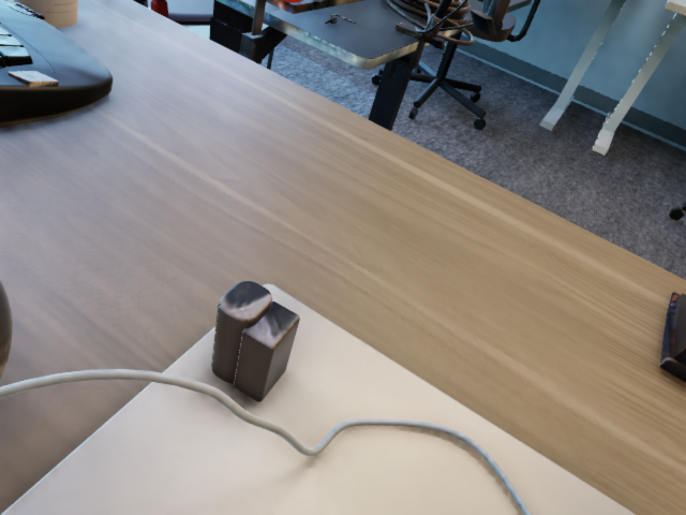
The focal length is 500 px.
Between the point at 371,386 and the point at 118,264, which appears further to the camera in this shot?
the point at 118,264

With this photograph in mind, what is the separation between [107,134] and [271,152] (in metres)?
0.140

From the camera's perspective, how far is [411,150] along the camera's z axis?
0.535 metres

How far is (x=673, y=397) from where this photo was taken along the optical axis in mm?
351

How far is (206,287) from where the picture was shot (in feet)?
1.061

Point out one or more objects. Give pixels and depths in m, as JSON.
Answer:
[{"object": "cable", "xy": [104, 376], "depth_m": 0.160}]

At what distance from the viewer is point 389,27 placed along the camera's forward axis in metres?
0.837

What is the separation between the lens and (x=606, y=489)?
283mm

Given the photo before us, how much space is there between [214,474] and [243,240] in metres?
0.182

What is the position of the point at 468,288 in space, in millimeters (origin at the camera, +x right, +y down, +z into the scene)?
(98, 24, 387)

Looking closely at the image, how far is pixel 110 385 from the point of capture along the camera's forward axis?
258mm

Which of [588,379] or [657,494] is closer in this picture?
[657,494]

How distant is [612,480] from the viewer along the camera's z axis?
289 millimetres

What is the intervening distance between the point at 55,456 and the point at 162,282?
118 mm

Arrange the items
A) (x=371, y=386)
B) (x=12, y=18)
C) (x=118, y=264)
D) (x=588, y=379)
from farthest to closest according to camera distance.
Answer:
(x=12, y=18) → (x=588, y=379) → (x=118, y=264) → (x=371, y=386)

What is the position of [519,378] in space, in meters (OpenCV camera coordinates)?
(0.117, 0.080, 0.330)

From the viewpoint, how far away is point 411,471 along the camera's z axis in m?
0.242

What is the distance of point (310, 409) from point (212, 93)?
386 millimetres
